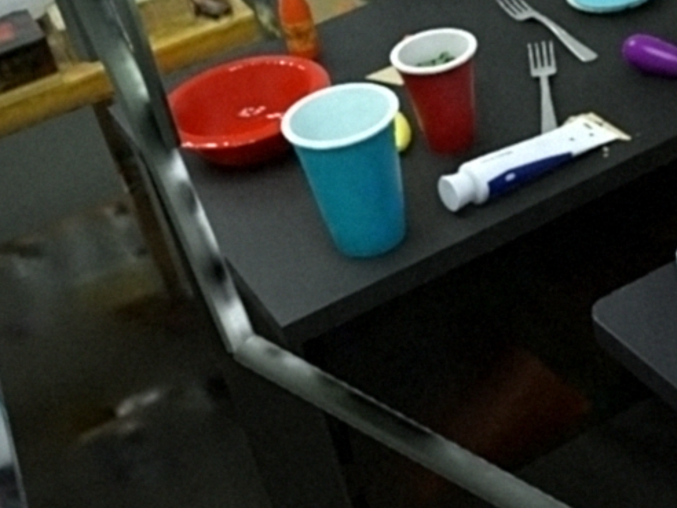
| range offset the orange bottle at pixel (297, 44) behind the purple toy eggplant at pixel (647, 55) | 0.19 m |
| the purple toy eggplant at pixel (647, 55) / the surface at (524, 475) distance | 0.82 m |
| the black box at pixel (14, 59) depth value | 1.36 m |
| depth of the red cup at pixel (450, 130) | 1.12 m |
